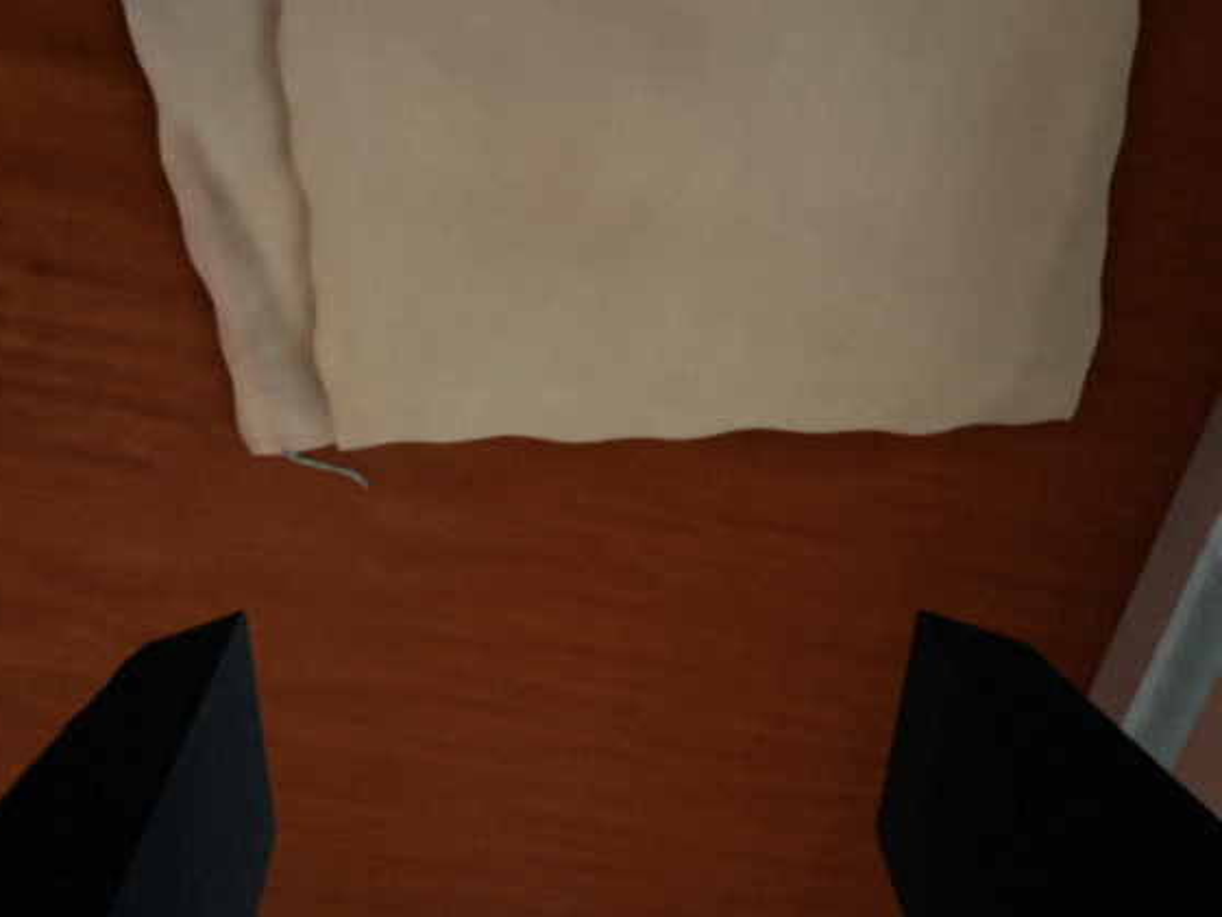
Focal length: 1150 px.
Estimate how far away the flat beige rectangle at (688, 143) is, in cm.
14.6
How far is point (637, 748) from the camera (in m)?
0.197
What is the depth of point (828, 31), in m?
0.138
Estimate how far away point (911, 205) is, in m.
0.148
